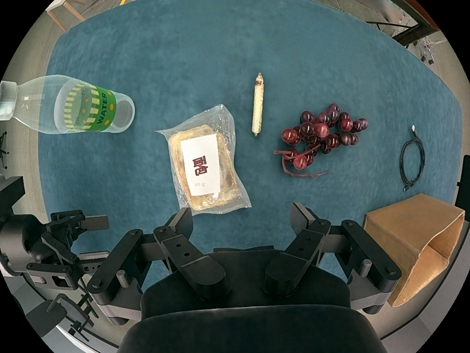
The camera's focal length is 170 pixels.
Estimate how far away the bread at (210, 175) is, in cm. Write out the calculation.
True size ~ 13.6 cm
Opposite edges: (191, 117), (222, 213)
Size in pixels = sqrt((222 - 191)**2 + (213 - 117)**2) = 101 px
Distance from the camera = focal length * true size / size in pixels = 170 * 13.6 / 101 = 22.9 cm
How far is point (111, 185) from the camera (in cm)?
26.9
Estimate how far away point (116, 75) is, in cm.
22.8
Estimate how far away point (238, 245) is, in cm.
28.9
